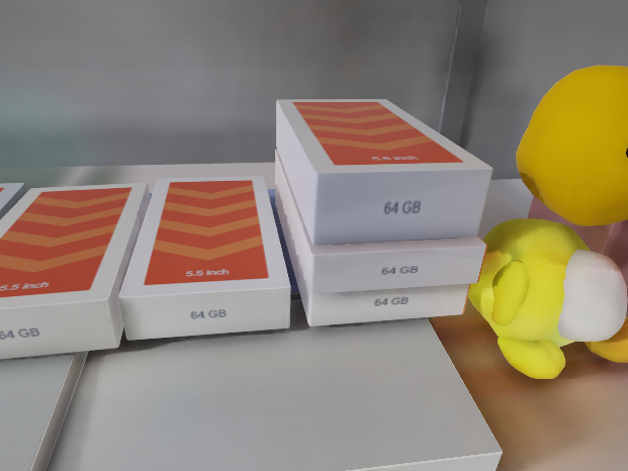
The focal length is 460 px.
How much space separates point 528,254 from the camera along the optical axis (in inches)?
9.07

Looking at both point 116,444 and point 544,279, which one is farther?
point 544,279

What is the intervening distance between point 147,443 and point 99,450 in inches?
0.68

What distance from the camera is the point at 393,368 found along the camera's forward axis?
209mm

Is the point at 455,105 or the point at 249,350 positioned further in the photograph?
the point at 455,105

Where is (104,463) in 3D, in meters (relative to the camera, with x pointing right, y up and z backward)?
(-0.077, -0.083, -0.164)

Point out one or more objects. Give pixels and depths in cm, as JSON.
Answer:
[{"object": "phone box", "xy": [32, 292], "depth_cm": 19.7}, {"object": "yellow plush toy", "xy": [603, 143], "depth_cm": 19.0}]

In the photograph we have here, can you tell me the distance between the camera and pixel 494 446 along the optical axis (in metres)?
0.176

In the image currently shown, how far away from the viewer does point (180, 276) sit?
216 mm

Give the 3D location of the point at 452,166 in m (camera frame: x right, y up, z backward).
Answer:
(0.061, 0.030, -0.205)

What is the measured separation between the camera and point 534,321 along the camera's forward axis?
0.734 feet

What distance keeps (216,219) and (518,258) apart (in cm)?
16.5

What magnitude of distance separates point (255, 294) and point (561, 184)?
0.476ft

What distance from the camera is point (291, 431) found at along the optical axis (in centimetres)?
17.9

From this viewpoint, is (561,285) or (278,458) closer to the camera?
(278,458)

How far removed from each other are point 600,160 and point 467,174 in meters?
0.051

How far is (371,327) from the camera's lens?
232 mm

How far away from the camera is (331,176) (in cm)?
19.3
